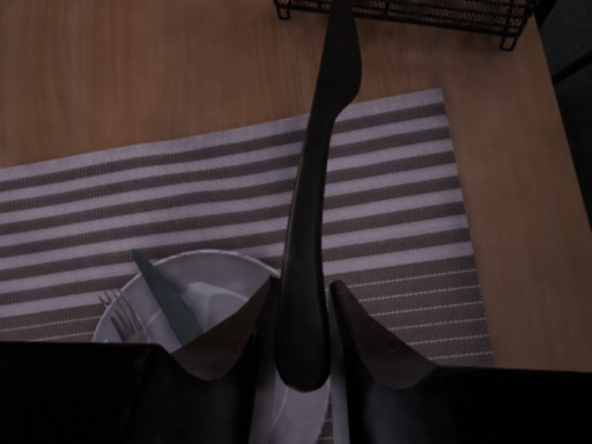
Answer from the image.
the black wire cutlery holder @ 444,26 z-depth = 13 in
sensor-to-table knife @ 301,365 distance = 5 in
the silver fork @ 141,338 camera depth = 14 in
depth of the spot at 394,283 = 13 in
